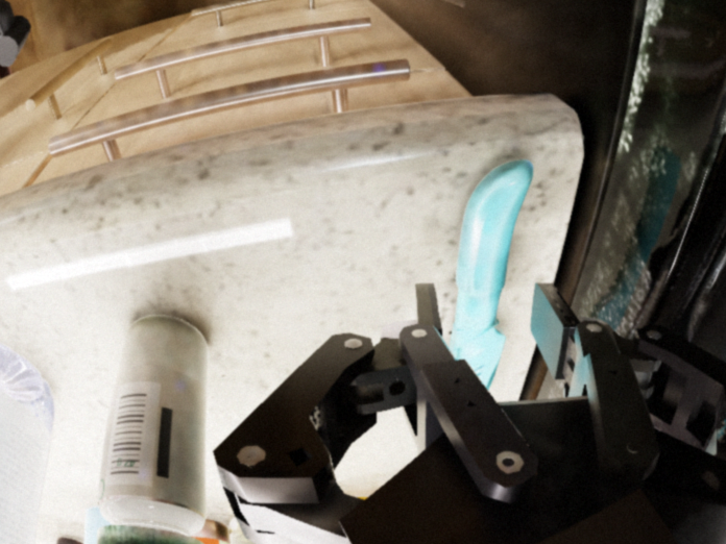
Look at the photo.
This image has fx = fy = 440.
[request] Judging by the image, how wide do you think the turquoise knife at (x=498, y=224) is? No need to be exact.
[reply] 0.02 m
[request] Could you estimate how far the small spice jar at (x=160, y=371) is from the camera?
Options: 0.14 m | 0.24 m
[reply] 0.14 m
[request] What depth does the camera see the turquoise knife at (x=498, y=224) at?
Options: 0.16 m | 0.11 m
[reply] 0.16 m
